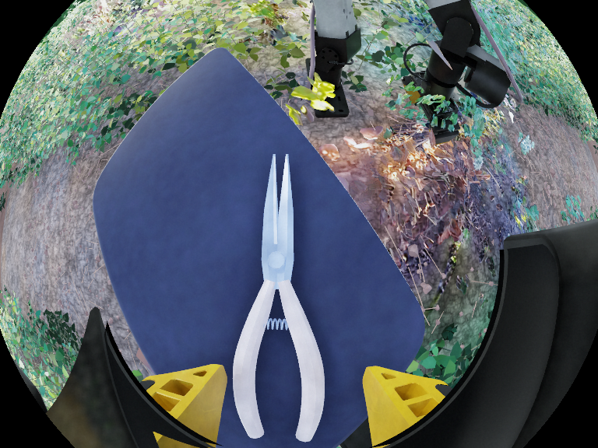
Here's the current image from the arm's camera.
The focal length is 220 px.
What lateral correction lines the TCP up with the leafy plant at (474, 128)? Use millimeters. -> 252 millimeters to the right.
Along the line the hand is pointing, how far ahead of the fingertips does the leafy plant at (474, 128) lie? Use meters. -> 0.182 meters.
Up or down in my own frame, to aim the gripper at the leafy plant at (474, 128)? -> Up.
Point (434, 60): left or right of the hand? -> Right.
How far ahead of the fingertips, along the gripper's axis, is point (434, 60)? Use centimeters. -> 20.2 centimeters.
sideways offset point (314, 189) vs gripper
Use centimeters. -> 1.1 centimeters to the right.
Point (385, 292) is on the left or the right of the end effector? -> Right.
